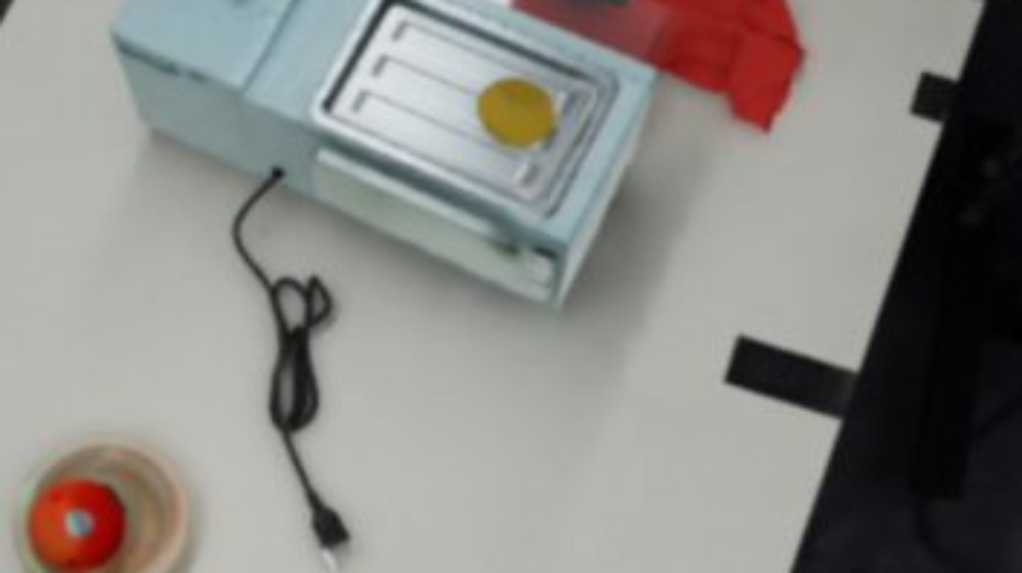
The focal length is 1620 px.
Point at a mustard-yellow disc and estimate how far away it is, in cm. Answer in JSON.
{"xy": [531, 108], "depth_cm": 138.0}
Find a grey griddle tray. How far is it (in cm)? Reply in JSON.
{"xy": [383, 91], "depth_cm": 139.9}
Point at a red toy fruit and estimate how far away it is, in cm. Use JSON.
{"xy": [73, 533], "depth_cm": 140.5}
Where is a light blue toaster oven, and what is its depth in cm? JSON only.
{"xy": [238, 1], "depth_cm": 142.3}
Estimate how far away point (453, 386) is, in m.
1.507
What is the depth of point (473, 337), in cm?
152.3
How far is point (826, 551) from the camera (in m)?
2.211
